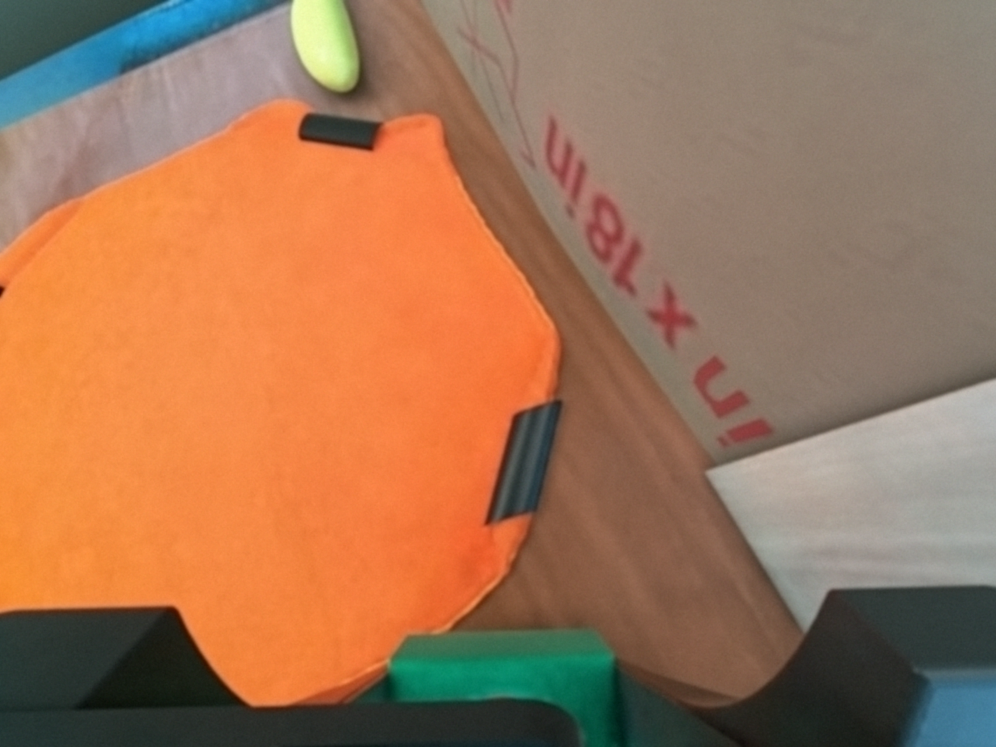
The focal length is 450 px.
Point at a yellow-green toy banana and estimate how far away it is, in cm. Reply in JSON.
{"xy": [324, 30], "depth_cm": 23.8}
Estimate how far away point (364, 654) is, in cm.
17.7
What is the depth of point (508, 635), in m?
0.14
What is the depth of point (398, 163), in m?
0.24
